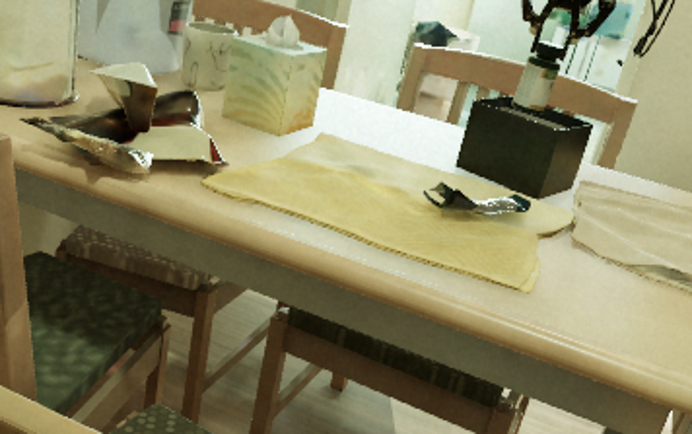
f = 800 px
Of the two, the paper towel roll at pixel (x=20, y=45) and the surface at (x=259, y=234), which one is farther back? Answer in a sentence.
The paper towel roll at pixel (x=20, y=45), it's more distant.
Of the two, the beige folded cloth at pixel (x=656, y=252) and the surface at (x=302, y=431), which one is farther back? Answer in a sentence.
The surface at (x=302, y=431), it's more distant.
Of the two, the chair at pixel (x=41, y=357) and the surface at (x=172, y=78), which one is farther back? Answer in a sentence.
The surface at (x=172, y=78), it's more distant.
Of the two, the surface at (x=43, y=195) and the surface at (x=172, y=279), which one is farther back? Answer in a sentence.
The surface at (x=172, y=279), it's more distant.
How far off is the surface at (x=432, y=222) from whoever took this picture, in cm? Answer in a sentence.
The camera is 102.2 centimeters from the surface at (x=432, y=222).
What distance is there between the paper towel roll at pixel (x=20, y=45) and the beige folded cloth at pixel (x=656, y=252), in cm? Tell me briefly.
approx 92.1 centimeters
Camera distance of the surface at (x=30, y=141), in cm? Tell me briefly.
Roughly 103.7 centimeters from the viewpoint.
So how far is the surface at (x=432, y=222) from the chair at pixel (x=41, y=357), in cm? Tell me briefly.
Straight line: 60.5 centimeters.
